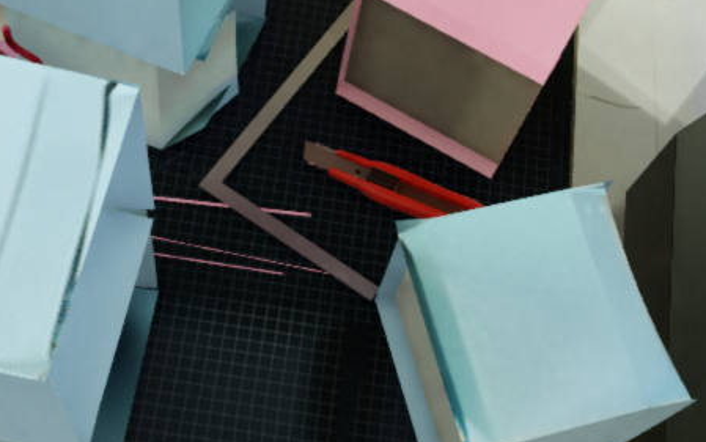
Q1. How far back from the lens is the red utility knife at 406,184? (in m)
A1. 0.871 m

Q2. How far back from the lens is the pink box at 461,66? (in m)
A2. 0.810 m

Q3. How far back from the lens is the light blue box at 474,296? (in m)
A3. 0.679 m

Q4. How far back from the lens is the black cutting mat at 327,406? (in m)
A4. 0.798 m

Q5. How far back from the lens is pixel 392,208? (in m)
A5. 0.866 m

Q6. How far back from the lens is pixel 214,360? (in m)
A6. 0.801 m

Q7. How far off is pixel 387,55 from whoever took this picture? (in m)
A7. 0.849 m

